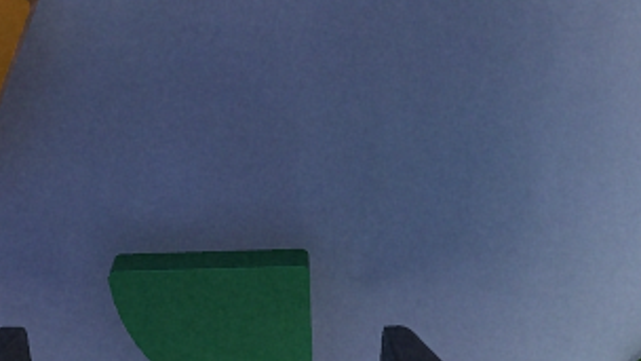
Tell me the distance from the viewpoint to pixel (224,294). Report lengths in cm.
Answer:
About 11.2 cm from the camera.
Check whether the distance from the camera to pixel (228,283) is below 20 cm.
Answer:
Yes
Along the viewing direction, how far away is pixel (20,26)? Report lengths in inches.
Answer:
Depth: 3.7 in.
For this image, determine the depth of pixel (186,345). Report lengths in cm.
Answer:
It's 11.5 cm away.
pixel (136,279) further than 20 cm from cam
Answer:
No
